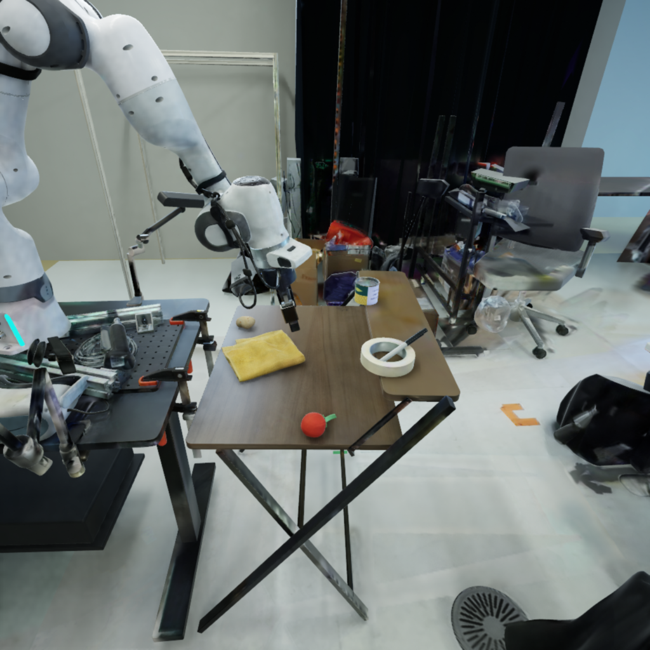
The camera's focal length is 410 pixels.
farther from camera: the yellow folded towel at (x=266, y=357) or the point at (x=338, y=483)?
The point at (x=338, y=483).

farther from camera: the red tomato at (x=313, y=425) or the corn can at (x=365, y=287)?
The corn can.

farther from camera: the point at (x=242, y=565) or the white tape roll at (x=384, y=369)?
The point at (x=242, y=565).

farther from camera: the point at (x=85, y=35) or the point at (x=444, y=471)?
The point at (x=444, y=471).

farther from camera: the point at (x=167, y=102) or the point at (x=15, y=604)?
The point at (x=15, y=604).

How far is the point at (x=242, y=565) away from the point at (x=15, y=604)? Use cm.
About 66 cm.

